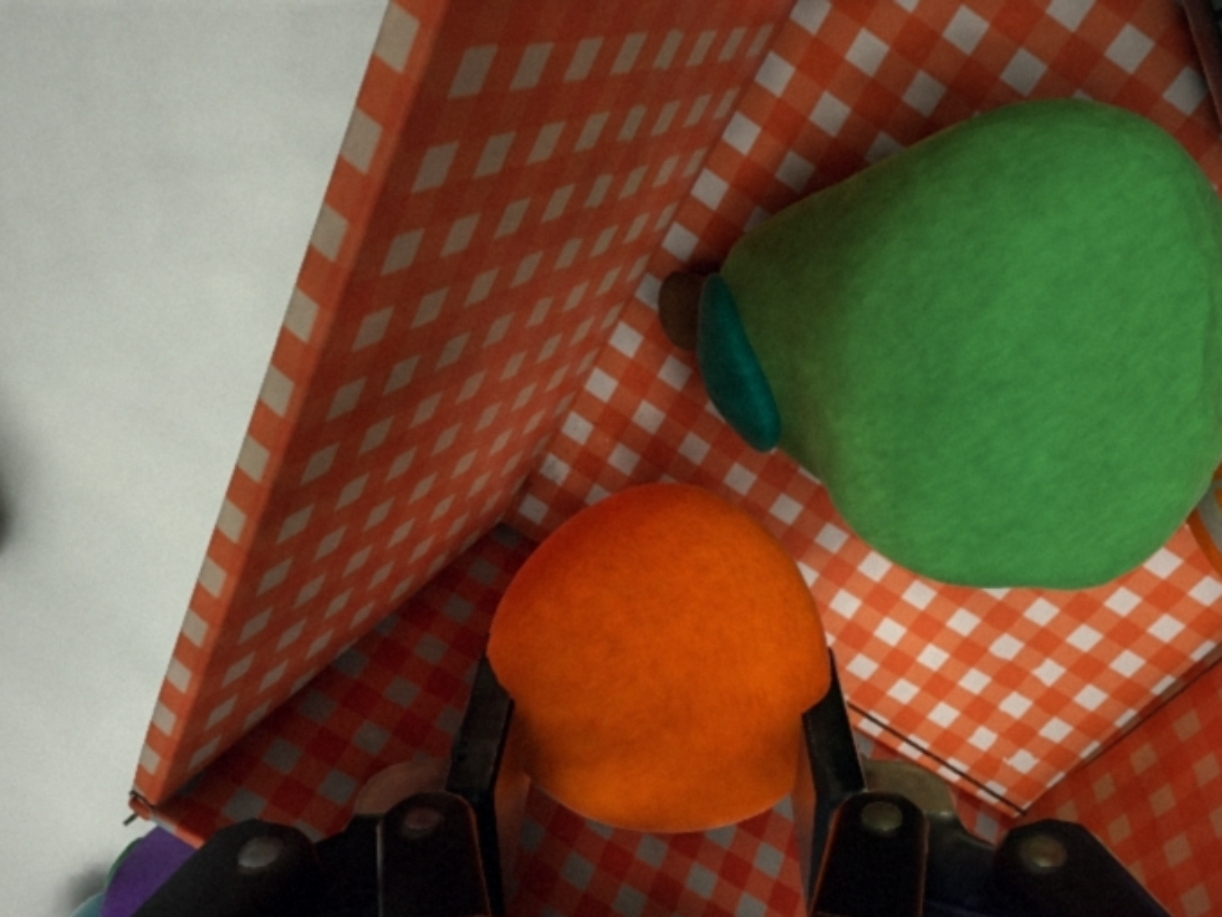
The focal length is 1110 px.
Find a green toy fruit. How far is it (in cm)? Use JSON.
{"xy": [1027, 347], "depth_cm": 12.9}
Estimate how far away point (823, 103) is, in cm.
17.7
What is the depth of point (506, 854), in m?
0.154
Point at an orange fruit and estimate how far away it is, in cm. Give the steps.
Pixel: (623, 712)
Edge pixels: (609, 496), (714, 828)
Size in pixels = sqrt((714 - 609)^2 + (828 - 496)^2) = 348 px
True size ≈ 5.3 cm
Depth = focal length * true size / size in pixels = 1110 * 5.3 / 348 = 16.9 cm
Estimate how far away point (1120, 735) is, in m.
0.221
